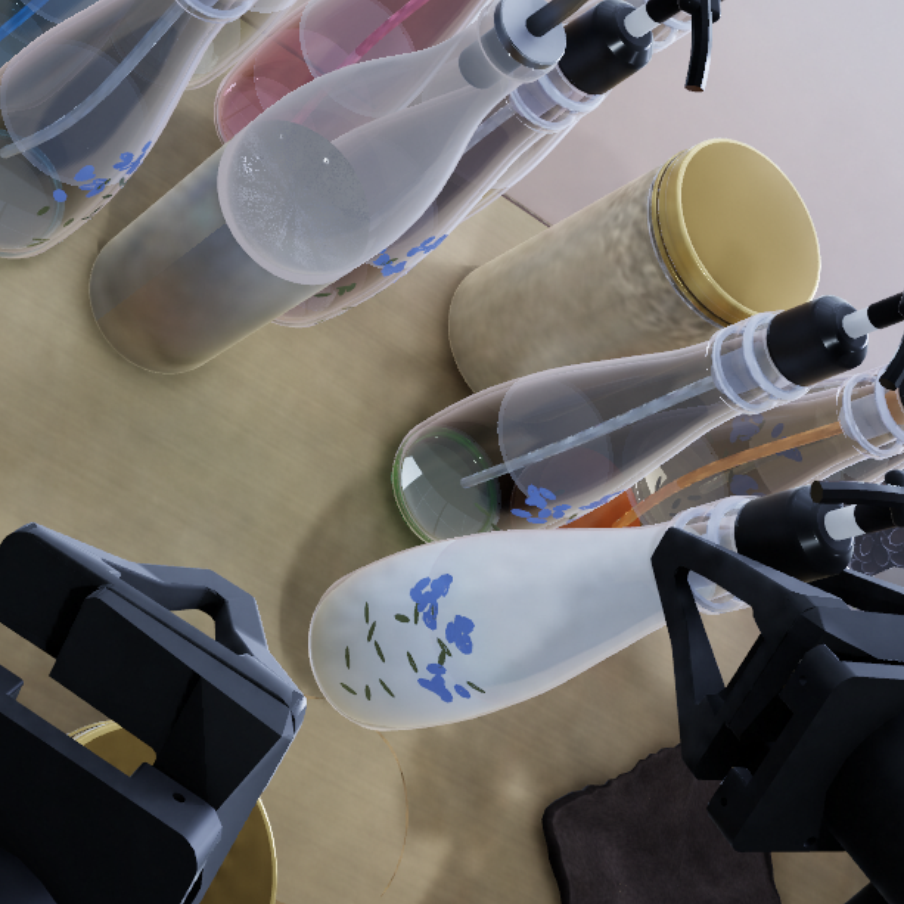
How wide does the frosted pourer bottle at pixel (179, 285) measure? Approximately 6.9 centimeters.
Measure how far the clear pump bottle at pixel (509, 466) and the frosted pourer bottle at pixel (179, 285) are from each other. Approximately 16.8 centimeters.
